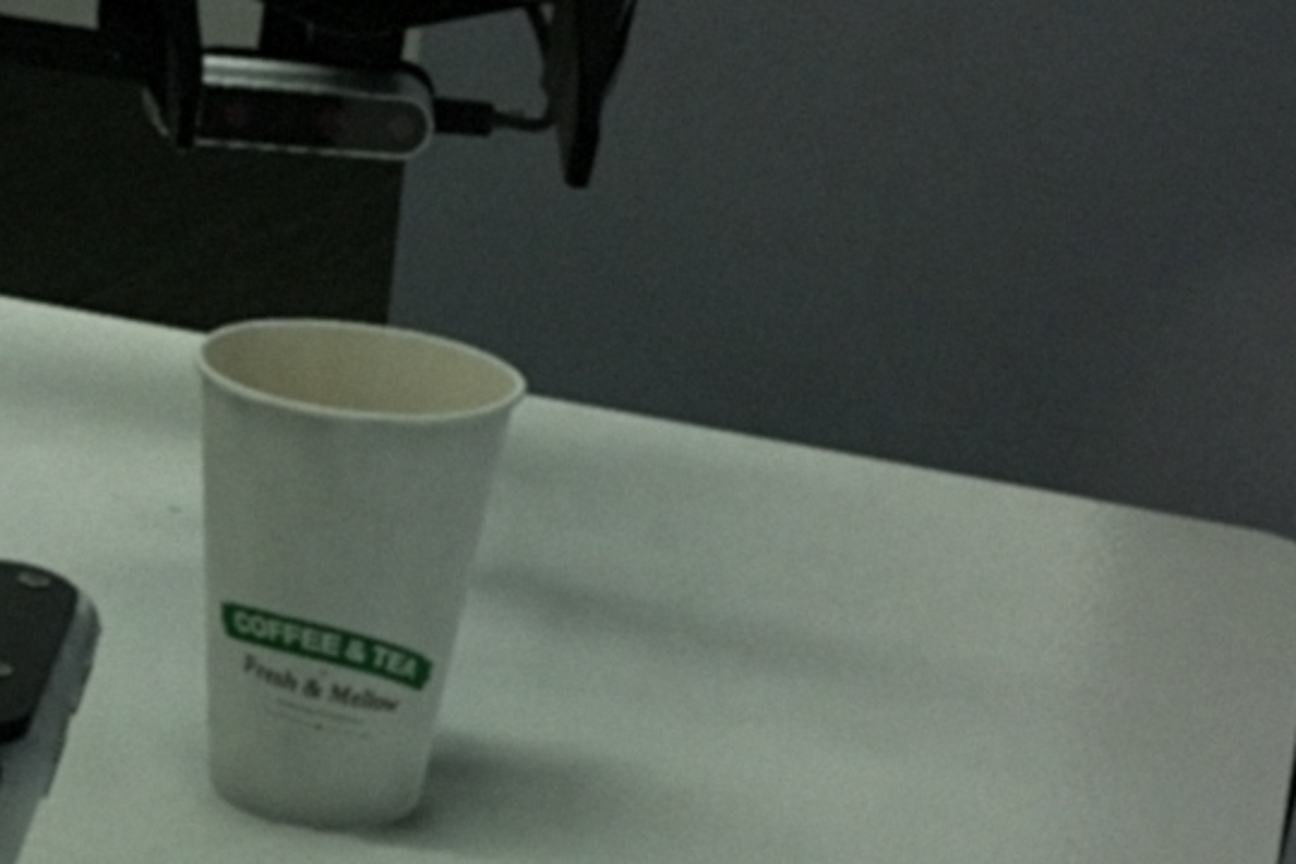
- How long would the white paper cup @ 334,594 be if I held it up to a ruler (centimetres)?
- 13.6 cm
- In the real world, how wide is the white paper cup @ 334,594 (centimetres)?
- 6.9 cm
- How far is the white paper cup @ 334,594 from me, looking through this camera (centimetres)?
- 80.7 cm
